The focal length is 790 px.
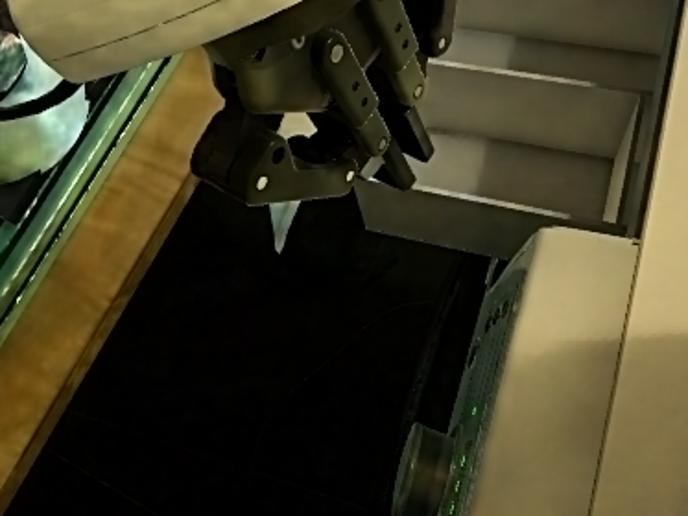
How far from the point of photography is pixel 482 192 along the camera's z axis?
0.527 m

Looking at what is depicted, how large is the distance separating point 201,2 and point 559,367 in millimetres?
278

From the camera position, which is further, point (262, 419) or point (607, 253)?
point (262, 419)

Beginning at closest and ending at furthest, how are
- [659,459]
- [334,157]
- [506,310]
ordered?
[334,157] → [659,459] → [506,310]

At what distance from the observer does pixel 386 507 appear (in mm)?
489

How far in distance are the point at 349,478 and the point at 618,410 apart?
3.437 feet

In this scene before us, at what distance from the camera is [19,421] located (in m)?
0.626

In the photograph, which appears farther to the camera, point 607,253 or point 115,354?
point 115,354

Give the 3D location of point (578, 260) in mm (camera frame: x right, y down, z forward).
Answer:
(108, 1, 378)

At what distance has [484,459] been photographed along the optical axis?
13.97 inches

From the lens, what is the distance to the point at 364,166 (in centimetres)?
29.8

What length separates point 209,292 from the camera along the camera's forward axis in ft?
4.908

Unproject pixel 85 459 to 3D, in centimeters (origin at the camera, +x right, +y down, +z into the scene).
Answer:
(-47.1, 36.9, 141.6)

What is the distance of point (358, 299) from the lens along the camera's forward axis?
4.767 feet

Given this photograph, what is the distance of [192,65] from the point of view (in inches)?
28.62

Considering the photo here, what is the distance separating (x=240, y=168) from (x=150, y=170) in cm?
47.6

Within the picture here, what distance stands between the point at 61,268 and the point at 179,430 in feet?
2.640

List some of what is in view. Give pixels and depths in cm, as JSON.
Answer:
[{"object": "washing machine knob", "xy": [417, 504], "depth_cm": 40.6}]
